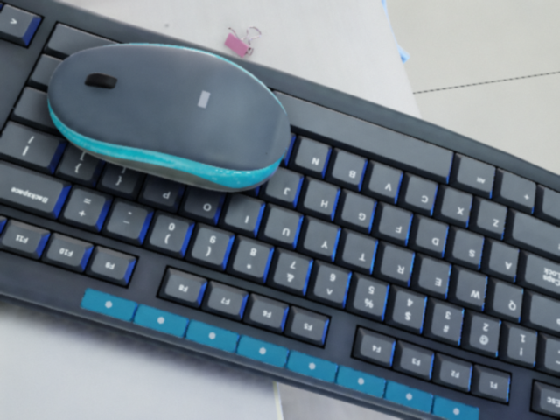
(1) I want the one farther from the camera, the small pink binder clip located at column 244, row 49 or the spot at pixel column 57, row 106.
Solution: small pink binder clip located at column 244, row 49
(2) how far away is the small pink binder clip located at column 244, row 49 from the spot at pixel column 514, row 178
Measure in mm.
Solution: 185
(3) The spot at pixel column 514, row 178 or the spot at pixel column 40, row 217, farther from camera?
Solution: spot at pixel column 514, row 178
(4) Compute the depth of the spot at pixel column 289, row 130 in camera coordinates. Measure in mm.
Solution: 266
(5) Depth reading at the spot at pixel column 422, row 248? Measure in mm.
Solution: 289
